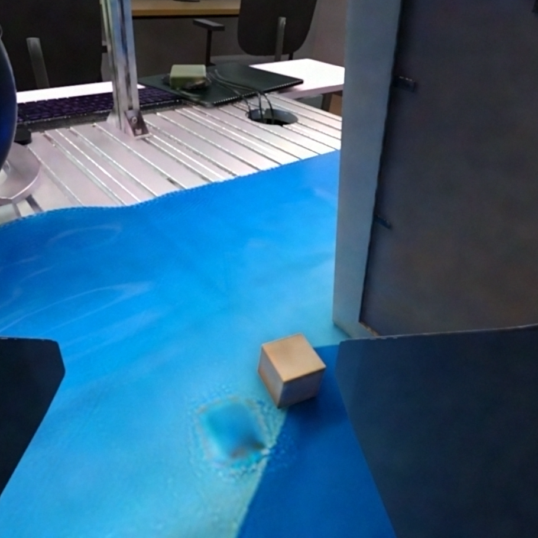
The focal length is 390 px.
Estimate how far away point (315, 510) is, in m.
0.202
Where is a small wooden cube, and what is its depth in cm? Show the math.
Location: (303, 373)
Edges: (280, 339), (303, 400)
Apparent span = √((303 − 280)² + (400 − 339)²) = 65 px
True span ≈ 4.1 cm
Distance = focal length × true span / apparent span = 390 × 4.1 / 65 = 24.6 cm
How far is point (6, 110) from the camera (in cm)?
33.1
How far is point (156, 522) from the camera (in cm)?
19.0
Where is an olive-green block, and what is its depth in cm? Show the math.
Location: (184, 77)
Edges: (163, 77), (208, 77)
Apparent span = 208 − 163 = 45 px
True span ≈ 9.6 cm
Distance = focal length × true span / apparent span = 390 × 9.6 / 45 = 83.2 cm
